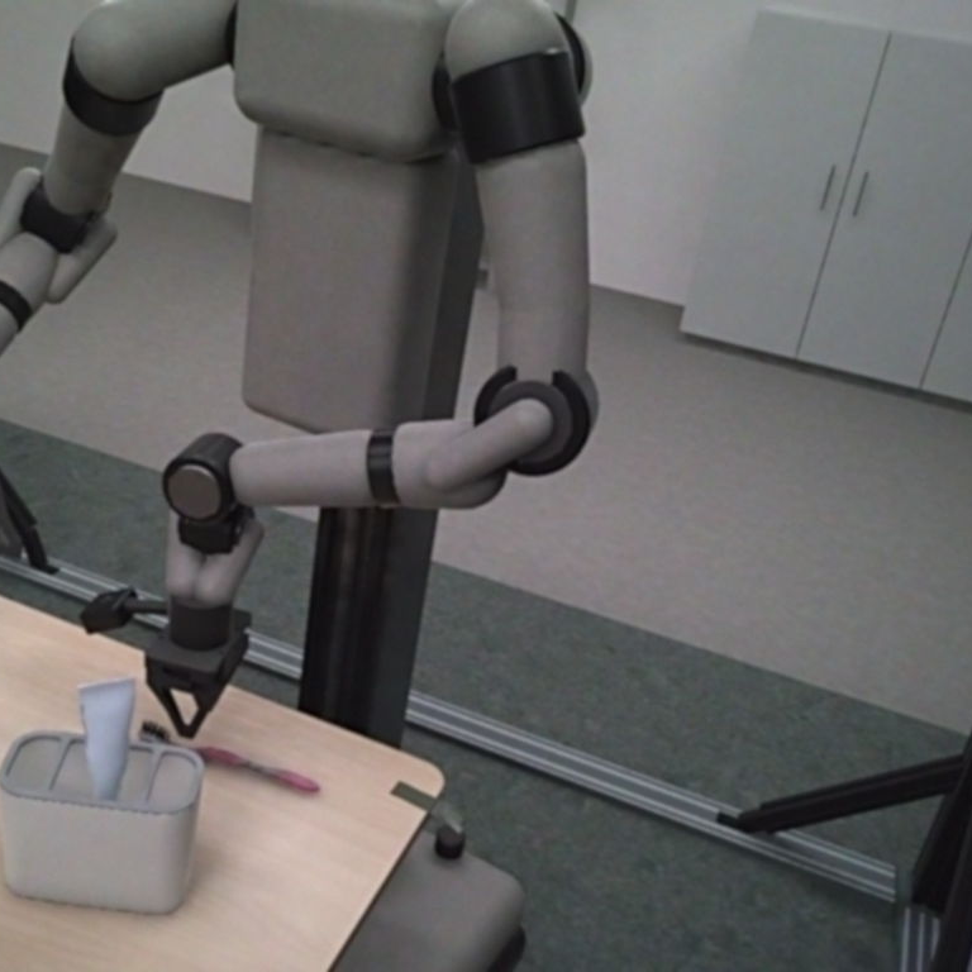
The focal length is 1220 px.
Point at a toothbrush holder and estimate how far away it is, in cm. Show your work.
Pixel: (156, 823)
Edges: (0, 810), (195, 834)
Span in the image = sqrt((195 - 0)^2 + (834 - 810)^2) = 196 px
Actual span: about 14.9 cm
Distance = focal length * actual span / span in the image = 1220 * 14.9 / 196 = 92.7 cm
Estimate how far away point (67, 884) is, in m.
0.959
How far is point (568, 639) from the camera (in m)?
2.494
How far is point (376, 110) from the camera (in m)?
0.975
